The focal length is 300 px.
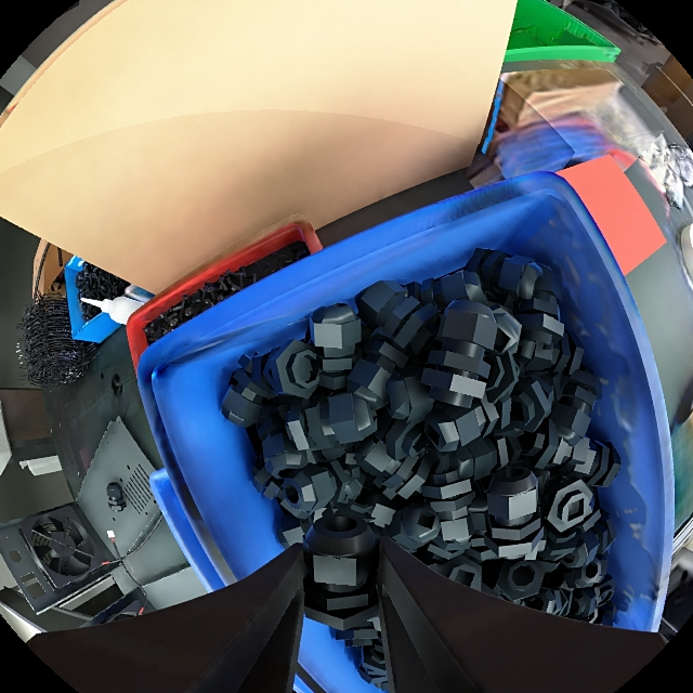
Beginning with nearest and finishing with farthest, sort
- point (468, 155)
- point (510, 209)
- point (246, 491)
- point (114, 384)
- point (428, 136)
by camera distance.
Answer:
point (510, 209), point (246, 491), point (428, 136), point (468, 155), point (114, 384)

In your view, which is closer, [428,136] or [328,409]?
[328,409]

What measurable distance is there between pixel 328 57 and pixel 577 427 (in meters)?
0.198

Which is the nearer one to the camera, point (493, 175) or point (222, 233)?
point (222, 233)

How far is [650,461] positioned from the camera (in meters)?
0.068

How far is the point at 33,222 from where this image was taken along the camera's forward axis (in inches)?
3.26

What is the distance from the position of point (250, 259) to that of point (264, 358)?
13.4cm

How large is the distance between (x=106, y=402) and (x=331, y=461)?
325 mm

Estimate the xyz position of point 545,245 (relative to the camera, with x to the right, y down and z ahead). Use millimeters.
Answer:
(83, -43, 103)

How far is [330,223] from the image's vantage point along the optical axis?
0.847ft

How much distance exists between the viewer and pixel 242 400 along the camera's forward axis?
0.126 m

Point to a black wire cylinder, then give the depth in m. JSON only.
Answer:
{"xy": [59, 364], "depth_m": 0.242}

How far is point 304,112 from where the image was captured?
0.408 ft

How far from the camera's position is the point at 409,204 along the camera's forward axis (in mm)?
250

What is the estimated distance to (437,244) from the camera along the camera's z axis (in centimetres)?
9.6

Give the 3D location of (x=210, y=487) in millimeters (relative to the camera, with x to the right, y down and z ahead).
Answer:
(-50, 52, 95)

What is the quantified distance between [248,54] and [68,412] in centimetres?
46.4

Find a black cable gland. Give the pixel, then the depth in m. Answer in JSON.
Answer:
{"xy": [340, 553], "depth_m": 0.060}

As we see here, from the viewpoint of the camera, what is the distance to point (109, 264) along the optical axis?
15.4 centimetres
